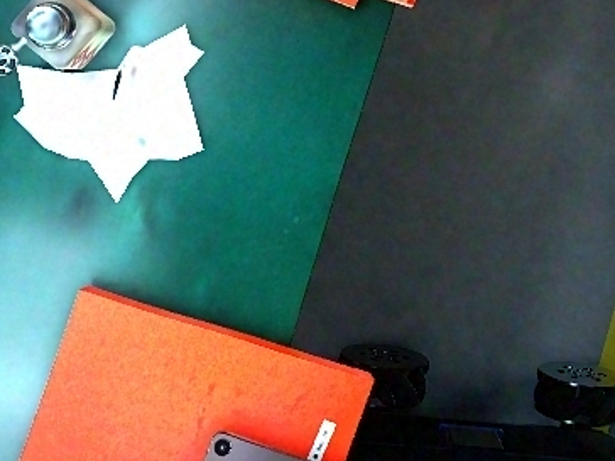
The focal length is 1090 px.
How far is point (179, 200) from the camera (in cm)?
99.2
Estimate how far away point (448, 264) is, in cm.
177.2
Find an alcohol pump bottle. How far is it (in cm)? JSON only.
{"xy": [90, 32], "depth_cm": 90.9}
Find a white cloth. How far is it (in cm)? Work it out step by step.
Position in the image: (156, 97)
Opposite edges: (37, 141), (190, 104)
Span in pixels = sqrt((190 - 37)**2 + (141 - 104)**2) = 157 px
Physical span ~ 13.8 cm
Distance from the camera = focal length * physical span / span in pixels = 1090 * 13.8 / 157 = 95.8 cm
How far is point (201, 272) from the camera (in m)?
0.99
